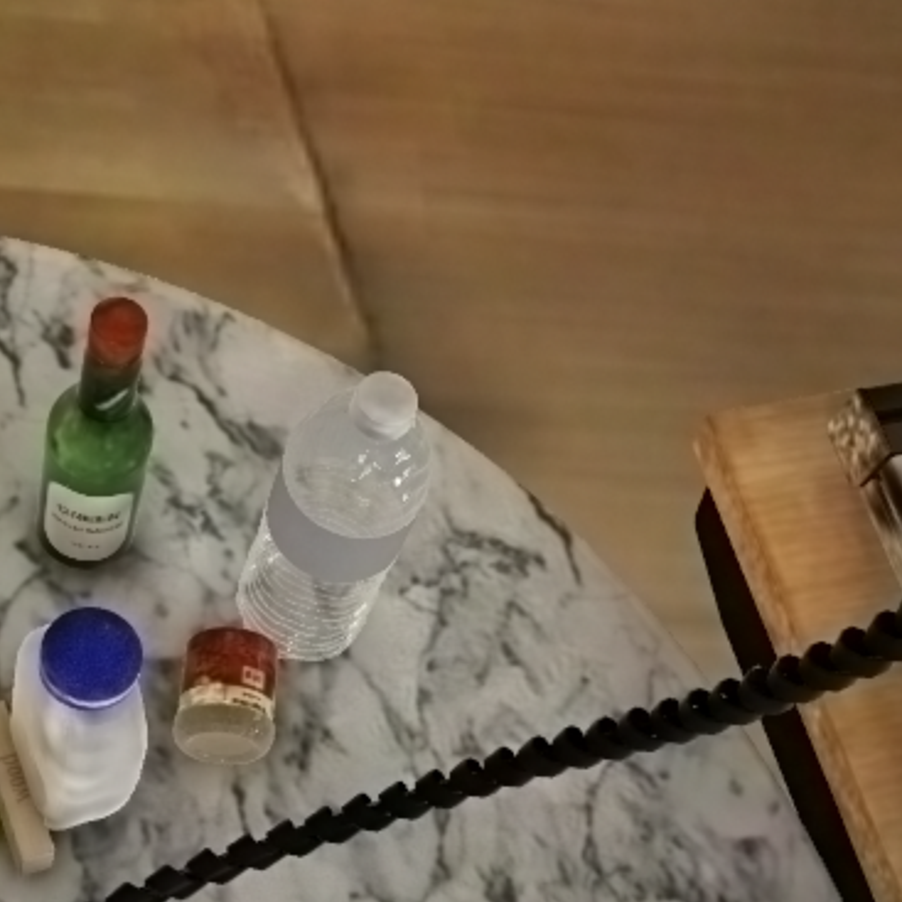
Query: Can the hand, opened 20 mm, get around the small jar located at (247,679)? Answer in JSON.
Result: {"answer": false}
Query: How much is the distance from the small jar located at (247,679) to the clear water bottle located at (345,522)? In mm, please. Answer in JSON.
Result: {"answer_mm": 108}
